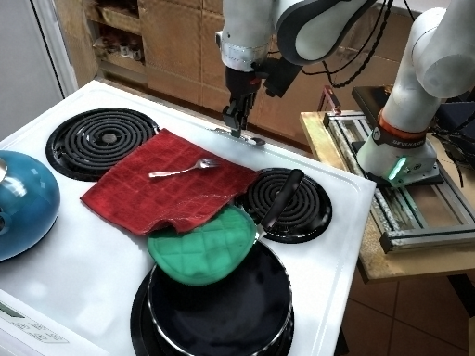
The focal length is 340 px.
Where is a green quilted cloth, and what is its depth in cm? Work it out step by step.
Location: (173, 249)
Edge pixels: (158, 265), (255, 230)
Span in pixels = sqrt((255 - 158)**2 + (265 - 230)**2) = 103 px
Physical span ~ 16.4 cm
Depth = focal length * physical span / span in pixels = 340 * 16.4 / 103 = 54.1 cm
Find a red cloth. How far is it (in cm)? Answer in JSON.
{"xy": [130, 189], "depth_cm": 66.5}
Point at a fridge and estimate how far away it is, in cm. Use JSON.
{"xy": [56, 27], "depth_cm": 100.1}
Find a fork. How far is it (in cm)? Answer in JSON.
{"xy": [199, 163], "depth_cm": 70.9}
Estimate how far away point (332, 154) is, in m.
1.04
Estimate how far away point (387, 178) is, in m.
0.91
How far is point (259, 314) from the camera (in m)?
0.51
